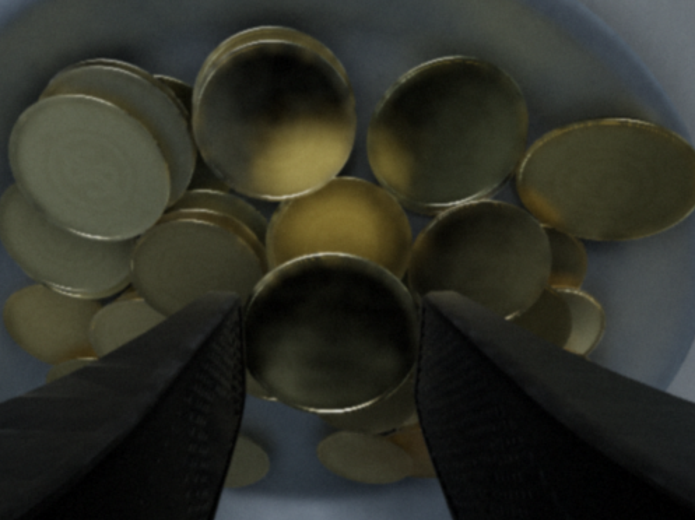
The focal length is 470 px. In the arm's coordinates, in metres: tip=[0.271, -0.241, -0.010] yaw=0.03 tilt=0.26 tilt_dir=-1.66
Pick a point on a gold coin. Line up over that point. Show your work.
Gold coin: at (111, 165)
Spot straight below the gripper: (329, 257)
Gap right in the picture: about -0.047 m
Gap up in the picture: about 0.023 m
Picture right, in the arm's axes = (cos(yaw), sin(yaw)) = (cos(0.03), sin(0.03)) = (1.000, 0.030)
Picture up, in the arm's axes = (-sin(yaw), cos(yaw)) = (-0.030, 1.000)
Move = gap right * picture right + gap up * picture up = -0.047 * (1.000, 0.030) + 0.023 * (-0.030, 1.000) = (-0.048, 0.022) m
Goal = tip + move = (0.271, -0.241) + (-0.048, 0.022) = (0.223, -0.219) m
Distance to move = sqrt((-0.048)^2 + 0.022^2) = 0.053 m
Lined up before the move (within 0.02 m)? 0.053 >= 0.02, so no
